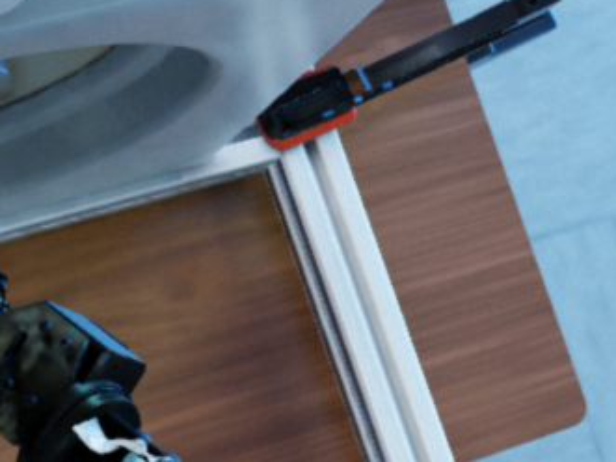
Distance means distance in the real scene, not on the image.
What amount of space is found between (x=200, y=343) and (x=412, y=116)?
0.661ft

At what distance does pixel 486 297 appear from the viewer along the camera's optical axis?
93.8 cm

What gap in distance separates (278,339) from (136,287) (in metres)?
0.090

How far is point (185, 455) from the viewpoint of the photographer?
85.9 centimetres

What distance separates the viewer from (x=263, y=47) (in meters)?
0.618

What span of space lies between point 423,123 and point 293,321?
0.155 meters

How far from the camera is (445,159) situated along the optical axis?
3.110 ft

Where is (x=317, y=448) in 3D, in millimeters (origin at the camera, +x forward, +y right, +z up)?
(884, 5, -127)

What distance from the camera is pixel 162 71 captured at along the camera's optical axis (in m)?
0.697

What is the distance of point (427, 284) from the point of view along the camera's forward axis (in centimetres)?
92.7

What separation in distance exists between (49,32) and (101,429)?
0.134m

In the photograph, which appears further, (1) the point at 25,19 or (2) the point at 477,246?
(2) the point at 477,246

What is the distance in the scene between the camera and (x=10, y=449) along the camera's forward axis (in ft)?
2.717

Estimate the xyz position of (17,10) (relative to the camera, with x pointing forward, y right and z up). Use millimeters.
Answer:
(477, -94, 71)

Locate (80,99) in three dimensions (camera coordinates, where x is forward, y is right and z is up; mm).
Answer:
(728, -111, 64)

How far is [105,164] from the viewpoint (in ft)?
2.491

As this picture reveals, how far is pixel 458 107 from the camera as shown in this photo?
95.8 cm

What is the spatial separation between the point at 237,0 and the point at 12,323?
0.139m

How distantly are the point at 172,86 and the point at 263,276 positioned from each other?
0.224 metres
